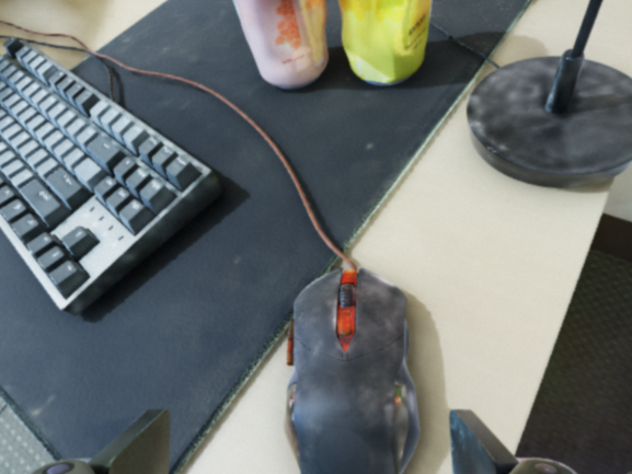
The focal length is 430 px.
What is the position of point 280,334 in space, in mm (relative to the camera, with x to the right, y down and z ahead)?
(-21, 58, 259)

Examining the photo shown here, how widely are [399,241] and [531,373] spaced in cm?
10.8

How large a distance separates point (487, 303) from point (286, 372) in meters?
0.124

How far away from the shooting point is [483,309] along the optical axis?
9.72 inches

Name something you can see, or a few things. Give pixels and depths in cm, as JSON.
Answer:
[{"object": "black computer mouse", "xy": [325, 427], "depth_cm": 19.4}, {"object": "black desk lamp", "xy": [558, 114], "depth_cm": 29.1}, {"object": "yellow-green soda can", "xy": [367, 9], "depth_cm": 31.5}, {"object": "pink soda can", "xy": [267, 19], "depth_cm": 32.7}]

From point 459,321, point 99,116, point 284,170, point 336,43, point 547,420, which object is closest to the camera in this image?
point 459,321

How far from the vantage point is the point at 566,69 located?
0.266 meters

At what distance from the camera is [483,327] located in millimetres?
241

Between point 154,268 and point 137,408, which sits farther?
point 154,268

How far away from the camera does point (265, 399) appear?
243 mm

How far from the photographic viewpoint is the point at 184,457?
0.230 m

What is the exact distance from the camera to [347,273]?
10.24 inches

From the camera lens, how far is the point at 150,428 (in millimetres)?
120

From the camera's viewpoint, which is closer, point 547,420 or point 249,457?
point 249,457

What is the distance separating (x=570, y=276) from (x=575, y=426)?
81.8 cm

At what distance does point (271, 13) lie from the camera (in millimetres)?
323

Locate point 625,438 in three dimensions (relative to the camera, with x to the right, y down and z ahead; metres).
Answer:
(0.617, 0.401, 0.843)

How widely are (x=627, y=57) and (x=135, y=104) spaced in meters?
0.437
